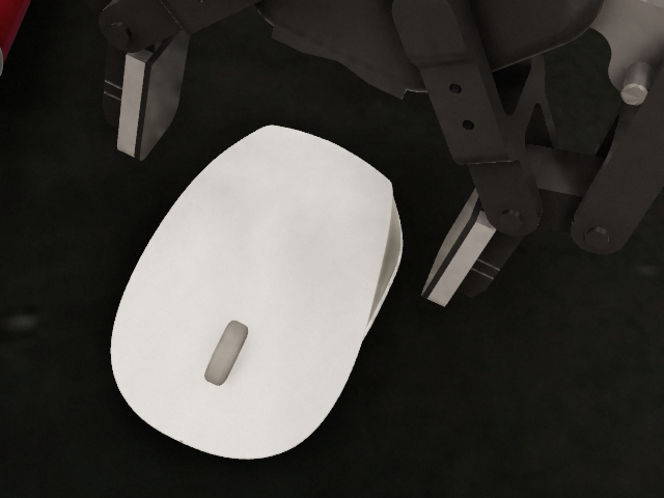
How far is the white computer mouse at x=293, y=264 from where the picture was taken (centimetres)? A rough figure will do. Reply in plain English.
Roughly 23 centimeters.

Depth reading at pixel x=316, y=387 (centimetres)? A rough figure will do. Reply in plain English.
23 centimeters or so.

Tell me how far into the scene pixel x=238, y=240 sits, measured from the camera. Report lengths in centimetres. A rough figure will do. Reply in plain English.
About 23 centimeters.

